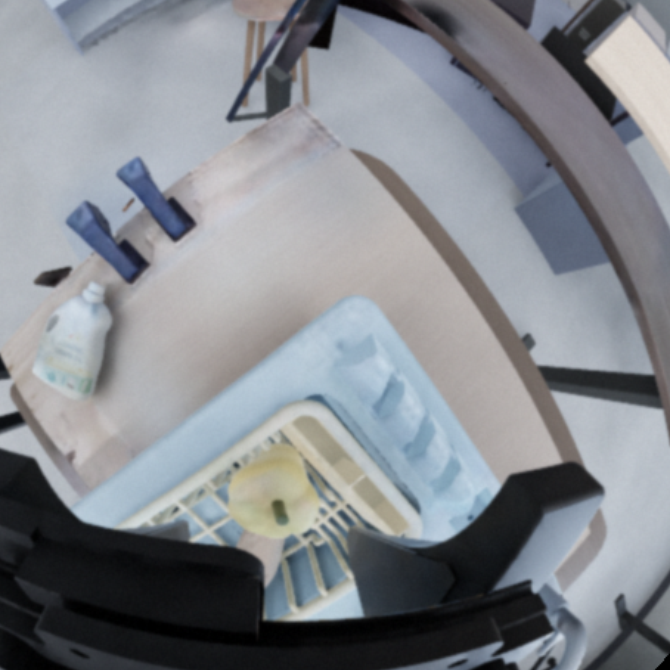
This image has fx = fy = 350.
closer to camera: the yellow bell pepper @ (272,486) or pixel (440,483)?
The yellow bell pepper @ (272,486)
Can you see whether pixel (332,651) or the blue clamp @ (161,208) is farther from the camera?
The blue clamp @ (161,208)
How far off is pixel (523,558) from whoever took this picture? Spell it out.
Forty-nine millimetres
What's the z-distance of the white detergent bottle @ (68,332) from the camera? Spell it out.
Two hundred seventeen millimetres
